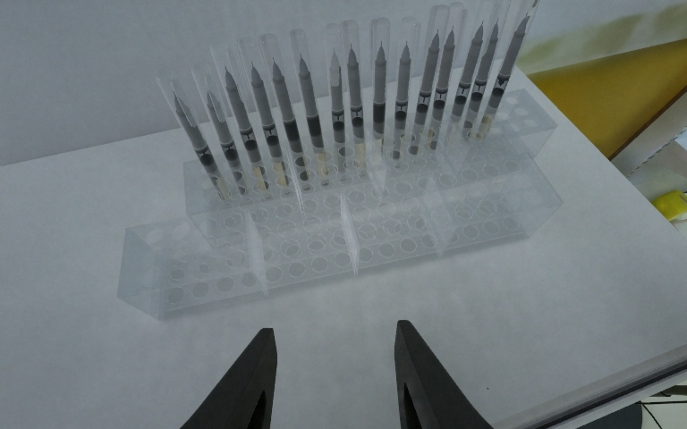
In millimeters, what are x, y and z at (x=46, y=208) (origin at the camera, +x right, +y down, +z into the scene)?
(-268, -5, 301)

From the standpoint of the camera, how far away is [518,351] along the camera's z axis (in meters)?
0.24

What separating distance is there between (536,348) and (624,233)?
139 millimetres

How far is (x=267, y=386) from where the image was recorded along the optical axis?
86 mm

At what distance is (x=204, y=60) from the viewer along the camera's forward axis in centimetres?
30.5

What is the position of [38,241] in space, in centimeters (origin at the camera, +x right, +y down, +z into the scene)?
(-25.9, 2.3, 28.4)

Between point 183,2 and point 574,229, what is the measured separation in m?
0.37

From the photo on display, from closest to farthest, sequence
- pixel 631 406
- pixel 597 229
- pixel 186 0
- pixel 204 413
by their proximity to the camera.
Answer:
pixel 204 413
pixel 186 0
pixel 597 229
pixel 631 406

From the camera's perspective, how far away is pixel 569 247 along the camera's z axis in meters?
0.28

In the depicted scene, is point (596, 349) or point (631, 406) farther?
point (631, 406)

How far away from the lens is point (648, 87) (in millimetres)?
784

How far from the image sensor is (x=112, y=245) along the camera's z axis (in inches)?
11.08

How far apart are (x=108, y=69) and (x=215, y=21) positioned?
0.331ft

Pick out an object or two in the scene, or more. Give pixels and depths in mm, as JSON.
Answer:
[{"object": "standing pen", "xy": [381, 25], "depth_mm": 202}, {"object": "pen rack", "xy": [474, 230], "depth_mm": 285}]

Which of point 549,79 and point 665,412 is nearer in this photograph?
point 549,79

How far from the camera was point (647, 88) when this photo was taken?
0.79m

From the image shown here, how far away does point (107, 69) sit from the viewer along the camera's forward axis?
28.5 cm

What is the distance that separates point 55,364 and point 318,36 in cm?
33.9
